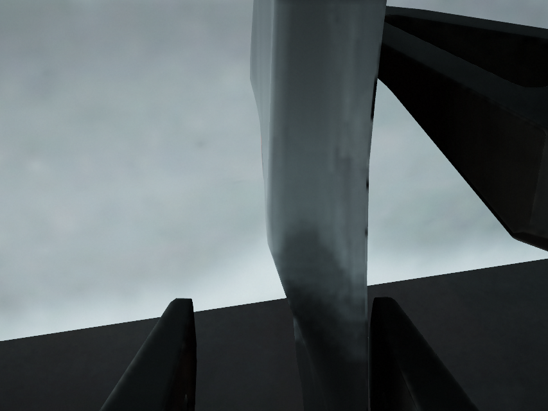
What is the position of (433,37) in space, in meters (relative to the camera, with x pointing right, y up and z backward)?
(0.034, 0.036, -0.162)

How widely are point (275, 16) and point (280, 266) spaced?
39 millimetres

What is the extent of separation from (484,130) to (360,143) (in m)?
0.05

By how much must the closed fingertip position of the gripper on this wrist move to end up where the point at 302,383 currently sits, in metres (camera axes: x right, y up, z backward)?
(0.005, -0.019, -0.041)

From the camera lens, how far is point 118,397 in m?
0.09

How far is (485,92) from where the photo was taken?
4.76 inches

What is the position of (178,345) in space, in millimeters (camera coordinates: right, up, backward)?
(-13, -19, -105)

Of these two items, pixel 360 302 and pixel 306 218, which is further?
pixel 306 218

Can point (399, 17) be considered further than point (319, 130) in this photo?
Yes

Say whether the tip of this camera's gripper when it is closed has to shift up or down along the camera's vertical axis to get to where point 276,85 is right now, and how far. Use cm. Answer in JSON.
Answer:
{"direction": "up", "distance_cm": 3.7}

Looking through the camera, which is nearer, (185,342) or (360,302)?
(360,302)

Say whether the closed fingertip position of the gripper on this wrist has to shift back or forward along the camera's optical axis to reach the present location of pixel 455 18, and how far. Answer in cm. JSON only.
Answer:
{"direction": "forward", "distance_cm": 3.9}

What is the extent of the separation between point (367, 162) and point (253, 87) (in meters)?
0.14

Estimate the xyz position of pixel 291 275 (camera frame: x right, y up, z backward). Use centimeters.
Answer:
(0.3, -1.1, -11.9)

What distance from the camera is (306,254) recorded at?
111 millimetres

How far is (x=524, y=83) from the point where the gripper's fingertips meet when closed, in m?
0.07

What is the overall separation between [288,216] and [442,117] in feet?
0.11

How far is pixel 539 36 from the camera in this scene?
155 millimetres

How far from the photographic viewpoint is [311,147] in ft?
0.34

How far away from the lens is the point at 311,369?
14.5 centimetres

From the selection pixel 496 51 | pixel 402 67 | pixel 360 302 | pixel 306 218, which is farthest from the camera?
pixel 496 51

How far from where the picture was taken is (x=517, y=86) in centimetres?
12.5

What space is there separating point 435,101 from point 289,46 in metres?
0.04

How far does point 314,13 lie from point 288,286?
0.150 feet

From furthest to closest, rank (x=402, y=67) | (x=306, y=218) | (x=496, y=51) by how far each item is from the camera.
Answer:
(x=496, y=51) > (x=402, y=67) > (x=306, y=218)

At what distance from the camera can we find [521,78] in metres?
0.16

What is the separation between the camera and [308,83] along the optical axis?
101mm
